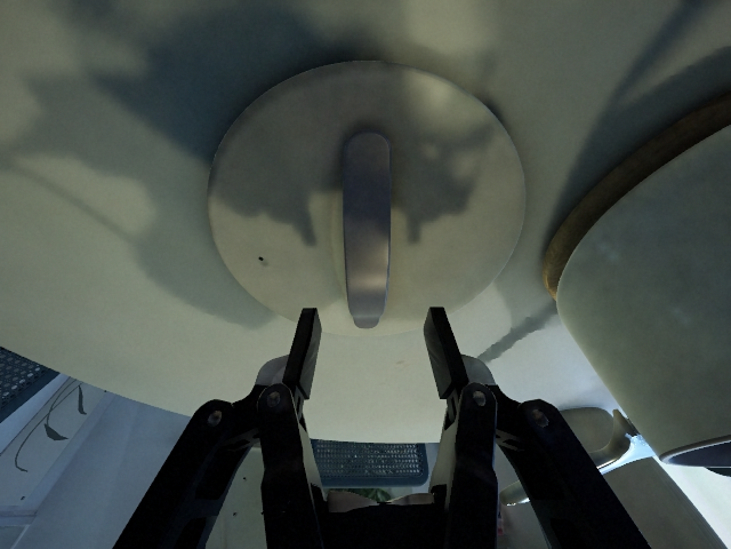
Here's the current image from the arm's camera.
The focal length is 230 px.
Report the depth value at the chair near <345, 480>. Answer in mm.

around 811 millimeters

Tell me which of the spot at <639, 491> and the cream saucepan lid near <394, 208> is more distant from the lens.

the spot at <639, 491>

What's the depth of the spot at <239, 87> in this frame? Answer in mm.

around 106 millimeters

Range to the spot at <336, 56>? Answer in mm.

around 99 millimeters

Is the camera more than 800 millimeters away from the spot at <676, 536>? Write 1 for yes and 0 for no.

0

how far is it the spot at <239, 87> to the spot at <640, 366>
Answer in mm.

around 228 millimeters

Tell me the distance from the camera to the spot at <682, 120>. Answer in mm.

around 114 millimeters

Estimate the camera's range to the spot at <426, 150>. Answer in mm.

around 110 millimeters

